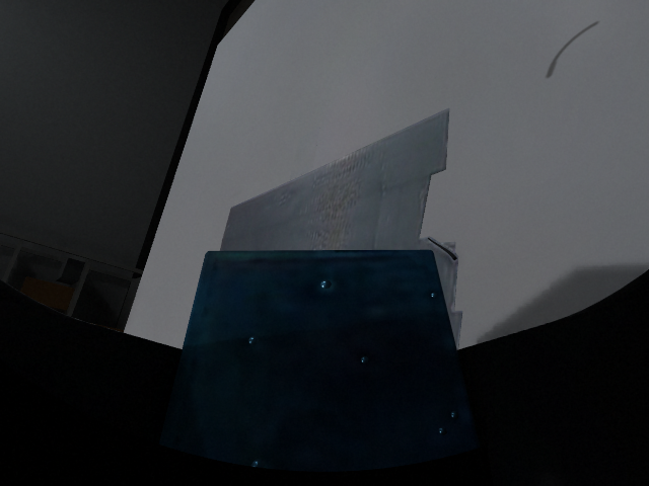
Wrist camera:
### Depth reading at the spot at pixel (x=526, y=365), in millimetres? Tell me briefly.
About 62 mm.

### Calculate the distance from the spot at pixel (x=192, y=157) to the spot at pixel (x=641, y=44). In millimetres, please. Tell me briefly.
706 mm or so.

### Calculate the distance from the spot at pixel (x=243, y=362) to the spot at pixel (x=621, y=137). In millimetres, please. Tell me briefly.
~198 mm

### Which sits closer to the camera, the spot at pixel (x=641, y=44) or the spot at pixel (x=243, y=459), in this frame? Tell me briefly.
The spot at pixel (x=243, y=459), by the look of it.

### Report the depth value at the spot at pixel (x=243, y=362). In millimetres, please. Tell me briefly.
Somewhere near 85 mm.

